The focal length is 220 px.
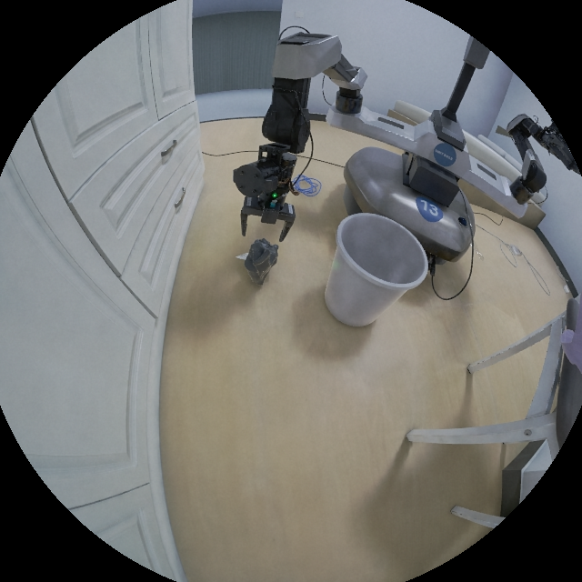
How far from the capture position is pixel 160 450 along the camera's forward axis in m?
0.36

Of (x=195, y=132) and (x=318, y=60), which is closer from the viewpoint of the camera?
(x=318, y=60)

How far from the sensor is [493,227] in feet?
3.62

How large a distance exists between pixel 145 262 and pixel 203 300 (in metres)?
0.22

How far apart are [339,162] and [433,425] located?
4.763 ft

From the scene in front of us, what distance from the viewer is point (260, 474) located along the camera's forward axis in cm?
36.7

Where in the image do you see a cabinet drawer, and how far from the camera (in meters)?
(137,183), 0.344 meters

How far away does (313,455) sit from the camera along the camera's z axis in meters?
0.40

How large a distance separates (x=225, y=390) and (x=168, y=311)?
292 mm

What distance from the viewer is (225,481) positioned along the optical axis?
34.7cm

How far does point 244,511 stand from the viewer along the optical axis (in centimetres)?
30.5

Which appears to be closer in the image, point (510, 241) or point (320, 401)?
point (320, 401)

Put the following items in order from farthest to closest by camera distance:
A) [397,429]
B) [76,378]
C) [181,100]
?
[181,100], [397,429], [76,378]

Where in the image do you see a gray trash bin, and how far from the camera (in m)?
(376,262), 0.613 m

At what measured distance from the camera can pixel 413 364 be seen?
1.768 ft

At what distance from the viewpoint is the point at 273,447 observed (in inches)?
16.04

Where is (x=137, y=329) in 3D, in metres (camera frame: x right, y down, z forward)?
(-0.334, 0.084, 0.382)

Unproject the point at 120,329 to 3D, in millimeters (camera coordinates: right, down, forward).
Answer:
(-321, 73, 312)

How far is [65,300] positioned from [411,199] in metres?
0.79
